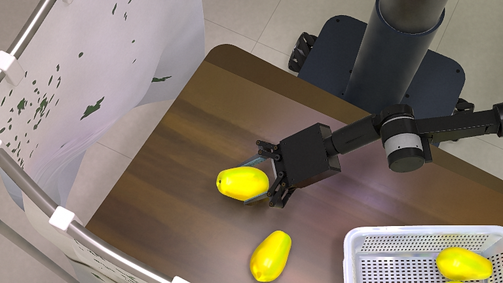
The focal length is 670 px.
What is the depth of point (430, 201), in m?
1.44
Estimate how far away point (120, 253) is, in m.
0.70
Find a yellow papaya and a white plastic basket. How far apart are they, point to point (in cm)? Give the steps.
Yellow papaya: pixel (251, 183), depth ≈ 129.6 cm
White plastic basket: pixel (350, 242), depth ≈ 129.9 cm
Gap in the image plane ≈ 22.5 cm
Depth gap = 129.9 - 129.6 = 0.3 cm
Distance = √(gap in the image plane² + depth gap²) = √(22.5² + 0.3²) = 22.5 cm
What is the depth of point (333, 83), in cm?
206.5
